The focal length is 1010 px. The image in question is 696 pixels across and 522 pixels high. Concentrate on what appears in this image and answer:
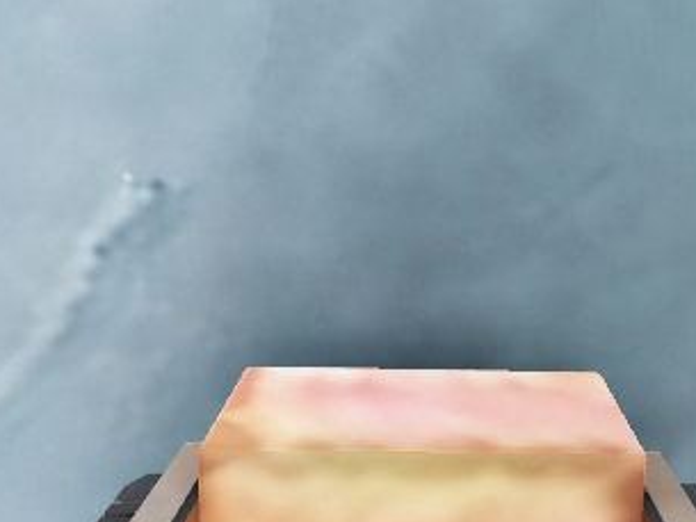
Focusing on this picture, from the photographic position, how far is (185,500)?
0.130 meters

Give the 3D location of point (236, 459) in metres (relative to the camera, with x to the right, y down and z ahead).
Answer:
(-0.014, 0.026, 0.128)

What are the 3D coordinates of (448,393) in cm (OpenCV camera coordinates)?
(1.5, 2.0, 15.0)

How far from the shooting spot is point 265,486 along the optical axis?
129 millimetres

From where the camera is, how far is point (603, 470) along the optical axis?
12.5cm

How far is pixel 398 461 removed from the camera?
127mm

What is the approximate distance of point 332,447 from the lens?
5.04 inches

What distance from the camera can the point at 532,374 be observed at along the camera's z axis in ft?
0.519

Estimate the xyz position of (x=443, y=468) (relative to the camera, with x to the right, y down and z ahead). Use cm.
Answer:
(1.2, 2.7, 12.7)

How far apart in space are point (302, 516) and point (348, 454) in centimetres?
1.0

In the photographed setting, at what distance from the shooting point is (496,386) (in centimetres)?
15.3

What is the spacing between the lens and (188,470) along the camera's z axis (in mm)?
140

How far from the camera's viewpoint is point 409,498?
0.128 m
